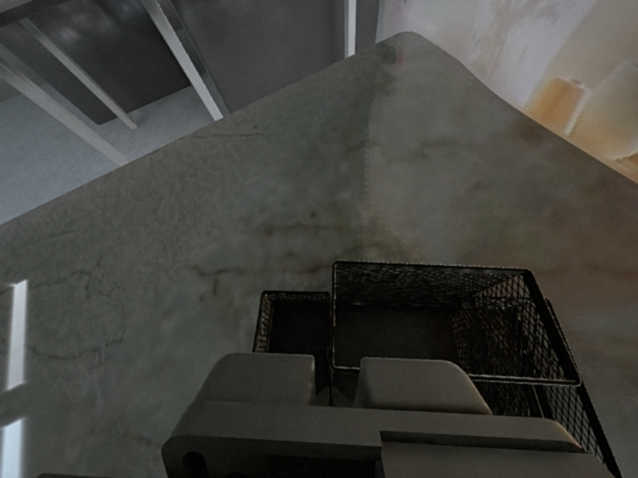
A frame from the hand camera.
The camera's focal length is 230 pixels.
For the log: distance between the black mesh desk organizer near (301, 328) and the surface at (404, 309) in cm? Roughly is fine. -> 9 centimetres
The black mesh desk organizer near (301, 328) is how far from the camera in cm? Roughly is fine. -> 20 centimetres
Compute the norm of the vector from the surface at (282, 338) to the surface at (176, 128). (Unit: cm) Roughly is fine. -> 173 centimetres
Verify: the surface at (404, 309) has smaller depth from the camera than the surface at (282, 86). -> yes
How far is the surface at (153, 273) from where the picture was taken in cm? Roughly is fine. -> 26 centimetres
Tell me the distance from the viewpoint to the surface at (282, 338). (Unit: cm) Roughly is fine. -> 19 centimetres
The surface at (458, 327) — depth in cm? Roughly is fine. -> 18 centimetres
What's the distance to the surface at (176, 128) from the camera position in cm? Roughly is fine. -> 146 centimetres
